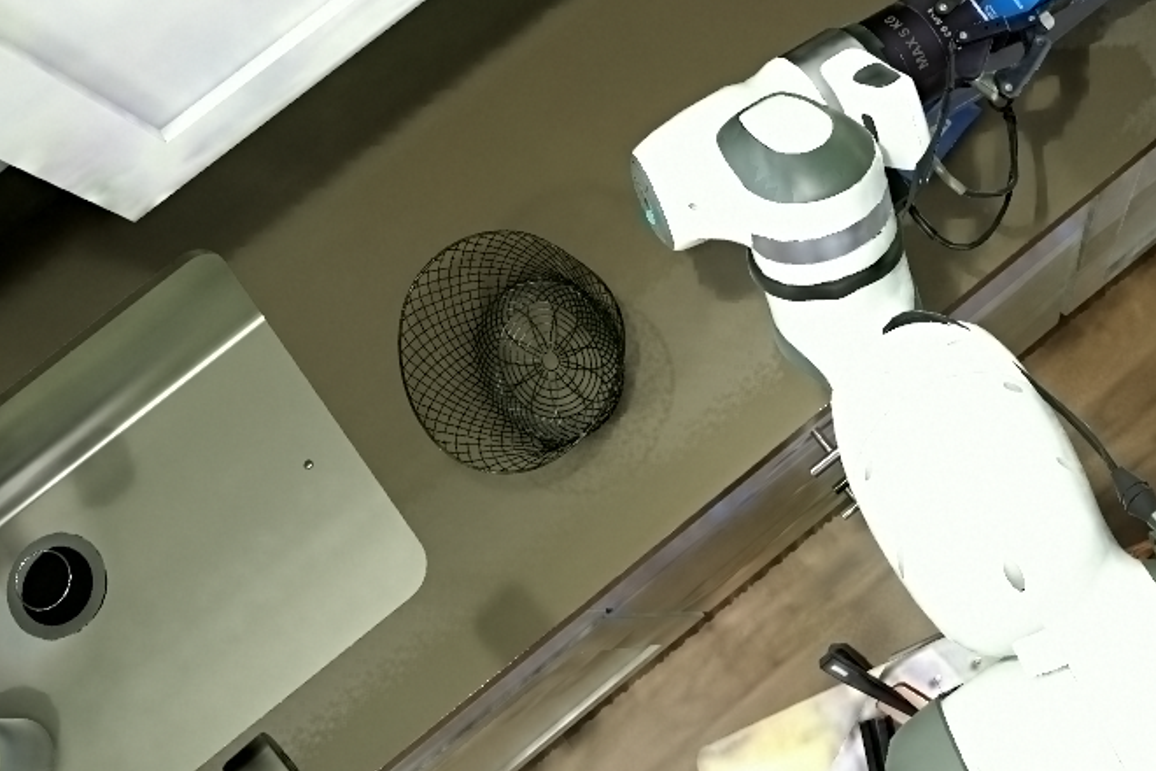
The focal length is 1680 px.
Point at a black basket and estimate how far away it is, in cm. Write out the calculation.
Location: (589, 302)
Endpoints: (437, 254), (578, 441)
Size in the image = √((578 - 437)² + (441 - 254)²) = 234 px
Physical size ≈ 20.5 cm
Distance = focal length × physical size / size in the image = 1680 × 20.5 / 234 = 147.2 cm
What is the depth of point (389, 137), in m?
1.551
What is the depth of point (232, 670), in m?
1.656
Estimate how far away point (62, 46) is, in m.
0.905
